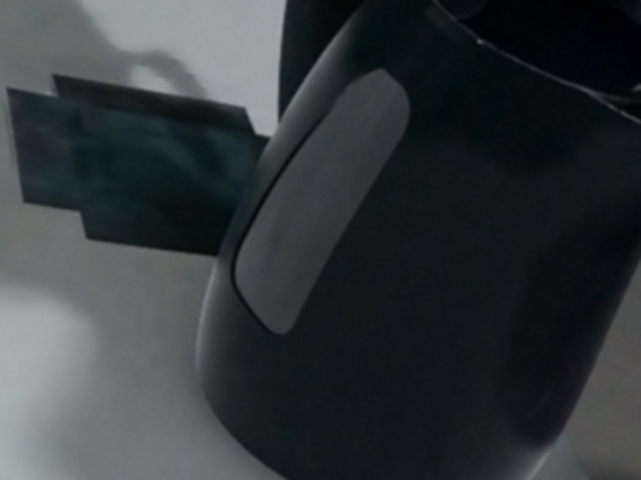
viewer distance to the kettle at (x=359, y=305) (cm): 55
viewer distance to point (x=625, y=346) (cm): 227
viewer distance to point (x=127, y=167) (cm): 75
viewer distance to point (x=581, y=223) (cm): 52
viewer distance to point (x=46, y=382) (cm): 60
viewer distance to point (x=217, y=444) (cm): 60
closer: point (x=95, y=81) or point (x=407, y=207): point (x=407, y=207)
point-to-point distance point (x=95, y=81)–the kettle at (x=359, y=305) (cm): 32
